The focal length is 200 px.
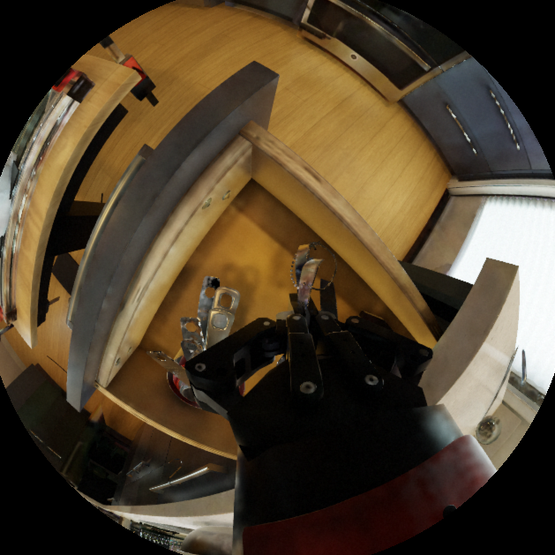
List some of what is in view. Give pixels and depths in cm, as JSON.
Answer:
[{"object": "oven door", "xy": [371, 67], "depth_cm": 59.0}, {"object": "drawer", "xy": [430, 110], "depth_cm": 63.9}]

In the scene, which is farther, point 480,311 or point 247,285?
point 247,285

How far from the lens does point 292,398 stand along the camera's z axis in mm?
63

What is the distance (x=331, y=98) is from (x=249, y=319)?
1233 mm

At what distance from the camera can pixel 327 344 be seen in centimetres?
10.0

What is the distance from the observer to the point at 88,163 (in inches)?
7.69

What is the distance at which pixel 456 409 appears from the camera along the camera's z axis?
0.343 feet

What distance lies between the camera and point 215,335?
16.0 cm

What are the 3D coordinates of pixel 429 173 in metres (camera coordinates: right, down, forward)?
(1.020, -0.697, 0.964)

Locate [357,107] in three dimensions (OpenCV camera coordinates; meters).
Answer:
(0.466, -0.984, 0.813)

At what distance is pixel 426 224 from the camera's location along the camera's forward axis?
3.424ft

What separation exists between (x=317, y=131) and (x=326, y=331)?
108.1 cm

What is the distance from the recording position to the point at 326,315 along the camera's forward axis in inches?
4.86

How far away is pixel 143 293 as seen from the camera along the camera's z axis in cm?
11.2

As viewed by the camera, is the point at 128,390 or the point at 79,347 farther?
the point at 128,390

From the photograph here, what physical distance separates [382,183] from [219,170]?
3.775 ft

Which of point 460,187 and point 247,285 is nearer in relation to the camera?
point 247,285

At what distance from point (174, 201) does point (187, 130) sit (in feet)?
0.132
